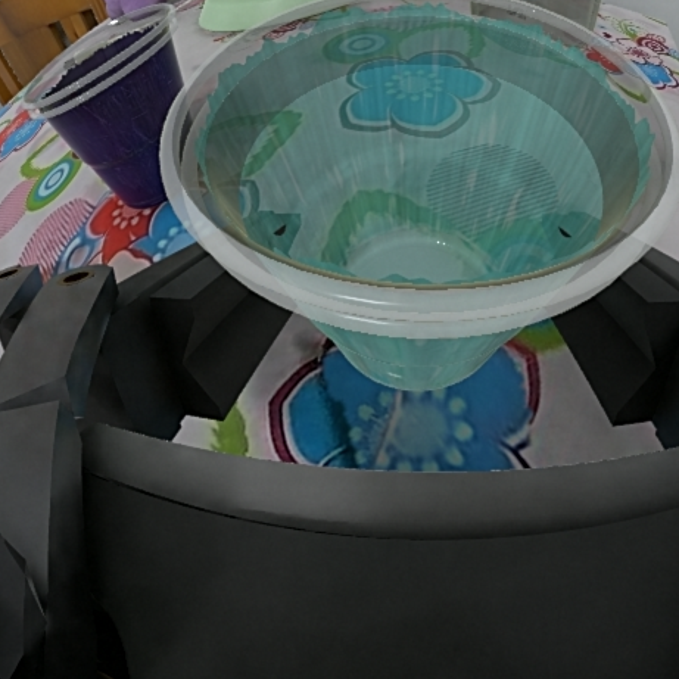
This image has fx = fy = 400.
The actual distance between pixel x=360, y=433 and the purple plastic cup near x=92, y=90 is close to 5.8 inches.
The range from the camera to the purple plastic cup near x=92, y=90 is 4.1 inches.
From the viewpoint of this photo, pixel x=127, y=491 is 0.9 inches away.
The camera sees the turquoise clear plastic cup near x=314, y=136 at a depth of 3.3 inches.
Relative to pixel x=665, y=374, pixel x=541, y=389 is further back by 2.6 inches.
